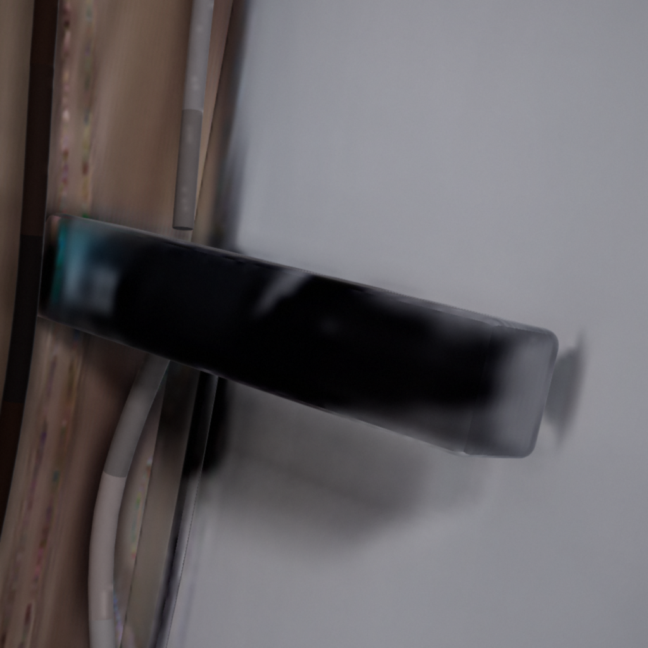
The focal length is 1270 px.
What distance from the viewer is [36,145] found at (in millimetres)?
337

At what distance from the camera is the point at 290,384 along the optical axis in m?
0.302

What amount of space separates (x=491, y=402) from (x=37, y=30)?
15.8 cm

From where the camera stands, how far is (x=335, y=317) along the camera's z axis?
0.969 feet

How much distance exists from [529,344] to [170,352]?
0.098 m

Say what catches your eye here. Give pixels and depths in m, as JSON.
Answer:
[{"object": "dark brown strip", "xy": [40, 126], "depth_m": 0.337}]

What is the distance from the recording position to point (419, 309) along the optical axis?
28.1 cm

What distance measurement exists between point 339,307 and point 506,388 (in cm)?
4.4

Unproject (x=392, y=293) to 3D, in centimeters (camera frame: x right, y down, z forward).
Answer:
(1.6, -0.7, 29.3)

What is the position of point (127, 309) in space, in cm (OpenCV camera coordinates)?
(-5.3, -0.4, 34.1)

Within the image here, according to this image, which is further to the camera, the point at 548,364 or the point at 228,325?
the point at 228,325

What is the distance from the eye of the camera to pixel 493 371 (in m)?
0.271

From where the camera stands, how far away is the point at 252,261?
0.317 meters

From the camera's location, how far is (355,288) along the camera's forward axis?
0.295 meters

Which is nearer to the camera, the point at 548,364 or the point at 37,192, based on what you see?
the point at 548,364

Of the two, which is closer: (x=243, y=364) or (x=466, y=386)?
(x=466, y=386)

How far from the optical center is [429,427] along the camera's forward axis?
0.276 m
